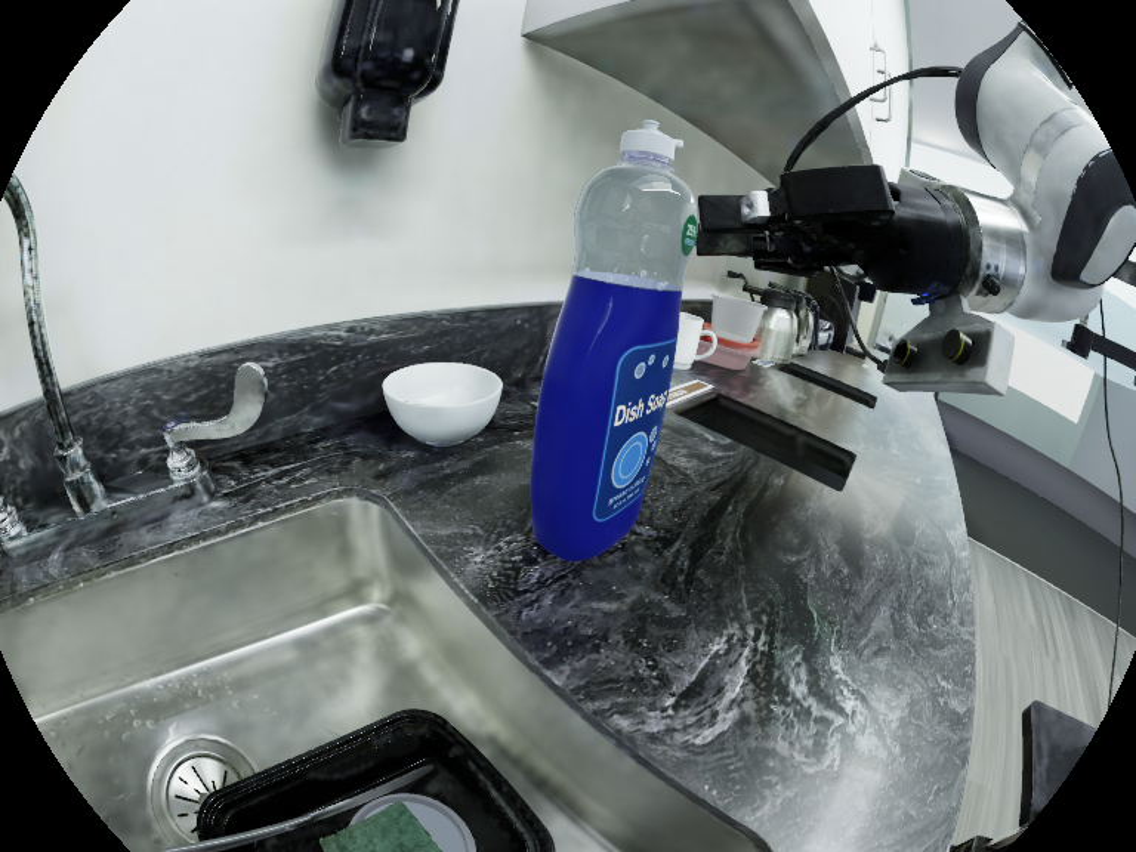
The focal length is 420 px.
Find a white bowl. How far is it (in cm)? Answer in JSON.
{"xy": [453, 413], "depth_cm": 34.9}
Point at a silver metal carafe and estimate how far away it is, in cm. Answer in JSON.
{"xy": [783, 329], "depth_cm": 82.6}
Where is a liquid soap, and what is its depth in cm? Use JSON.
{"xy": [617, 218], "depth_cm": 18.2}
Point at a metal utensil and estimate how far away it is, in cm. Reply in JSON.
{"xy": [302, 820], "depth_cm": 14.1}
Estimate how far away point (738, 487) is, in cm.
38.1
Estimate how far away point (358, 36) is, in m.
0.188
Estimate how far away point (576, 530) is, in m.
0.250
